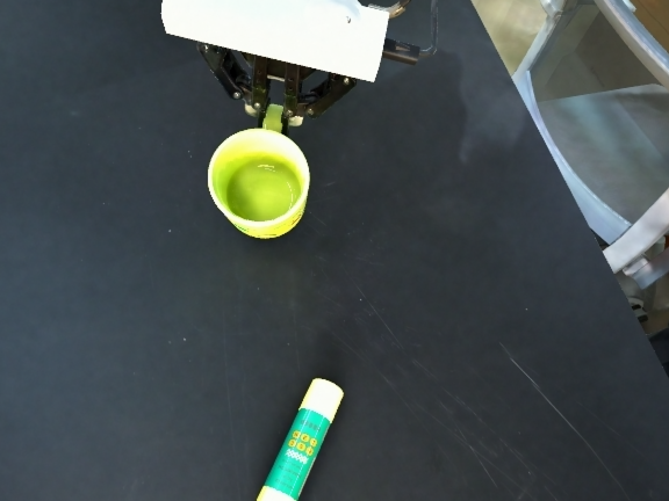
Operator: Range to the mug at 245,181?
Options: 33.8 cm | 55.8 cm | 20.5 cm | 12.4 cm
Robot: 55.8 cm
Operator: Which has the larger distance to the camera, the point at 175,207 or the glue stick at 289,483?
Options: the glue stick at 289,483 | the point at 175,207
Robot: the point at 175,207
Operator: dist the point at 436,113 to the mug at 245,181?
Options: 6.3 cm | 29.6 cm | 13.7 cm | 2.9 cm
Robot: 29.6 cm
Operator: Estimate the real-world distance between the point at 612,422 and the glue stick at 289,483.
Options: 16.9 cm | 32.4 cm
Robot: 32.4 cm
Operator: Estimate the camera's range to the point at 5,275.
Options: 51.9 cm | 97.9 cm
Robot: 51.9 cm
Operator: The point at 436,113: less than 100 cm from camera?
Options: No | Yes
Robot: Yes
